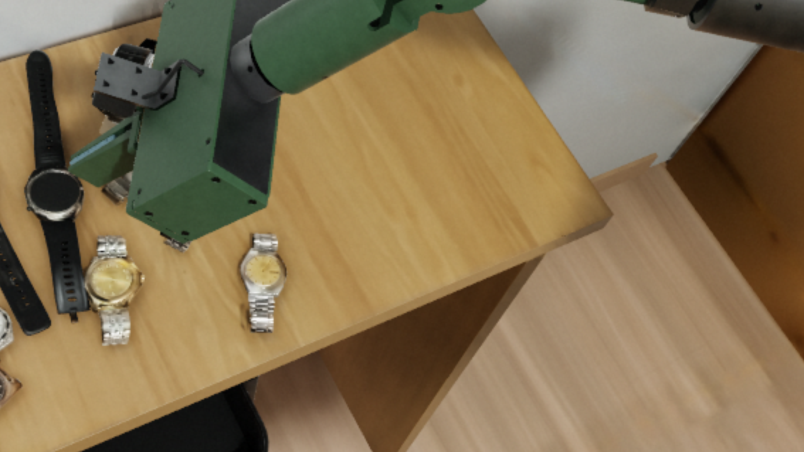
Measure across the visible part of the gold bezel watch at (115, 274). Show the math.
Actual size ≈ 7.7 cm
Endpoints: (100, 328), (125, 239)
Size in the image = sqrt((125 - 100)^2 + (328 - 239)^2) = 92 px
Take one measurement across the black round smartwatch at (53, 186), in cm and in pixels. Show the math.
Actual size ≈ 4.5 cm
Endpoints: (24, 191), (80, 182)
Size in the image = sqrt((80 - 24)^2 + (191 - 182)^2) = 57 px
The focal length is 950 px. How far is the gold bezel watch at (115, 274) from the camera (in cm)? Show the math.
Depth = focal length * actual size / size in the image = 950 * 7.7 / 92 = 79.5 cm
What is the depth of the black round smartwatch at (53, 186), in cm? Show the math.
Depth = focal length * actual size / size in the image = 950 * 4.5 / 57 = 75.0 cm
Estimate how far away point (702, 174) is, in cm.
188.8
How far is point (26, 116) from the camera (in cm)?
81.0
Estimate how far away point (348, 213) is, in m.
0.821
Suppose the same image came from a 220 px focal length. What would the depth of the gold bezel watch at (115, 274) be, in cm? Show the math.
Depth = focal length * actual size / size in the image = 220 * 7.7 / 92 = 18.4 cm
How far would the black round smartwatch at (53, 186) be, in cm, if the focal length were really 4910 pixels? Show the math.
Depth = focal length * actual size / size in the image = 4910 * 4.5 / 57 = 387.6 cm
